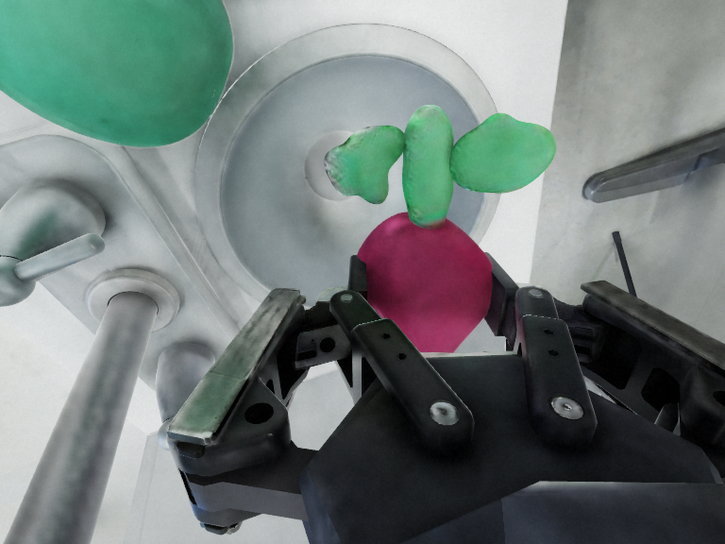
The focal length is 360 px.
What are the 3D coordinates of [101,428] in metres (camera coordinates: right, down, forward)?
(-0.085, 0.051, 0.116)

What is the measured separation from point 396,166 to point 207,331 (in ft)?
0.518

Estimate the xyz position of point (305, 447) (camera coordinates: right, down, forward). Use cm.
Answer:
(-3.7, 11.2, 23.0)

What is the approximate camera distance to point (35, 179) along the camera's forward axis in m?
0.134

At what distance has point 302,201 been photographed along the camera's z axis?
9.58 inches

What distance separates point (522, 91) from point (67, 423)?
23.1 centimetres

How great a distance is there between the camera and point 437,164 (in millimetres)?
134

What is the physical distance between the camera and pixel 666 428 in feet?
0.293

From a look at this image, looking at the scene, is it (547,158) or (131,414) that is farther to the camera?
(131,414)

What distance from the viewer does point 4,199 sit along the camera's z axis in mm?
136

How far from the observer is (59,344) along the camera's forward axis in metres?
0.197

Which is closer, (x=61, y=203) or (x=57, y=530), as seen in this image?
(x=57, y=530)

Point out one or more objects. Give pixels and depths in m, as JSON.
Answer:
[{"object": "tap handle", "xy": [66, 218], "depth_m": 0.128}, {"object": "grey tap", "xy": [107, 380], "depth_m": 0.129}, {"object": "plush beet", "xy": [414, 276], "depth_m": 0.139}]

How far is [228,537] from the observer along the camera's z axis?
0.199 meters

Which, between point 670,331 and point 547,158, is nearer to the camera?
point 670,331

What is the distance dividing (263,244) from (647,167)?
0.900 metres

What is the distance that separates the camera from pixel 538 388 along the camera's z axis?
7.9cm

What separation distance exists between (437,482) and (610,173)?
92.1cm
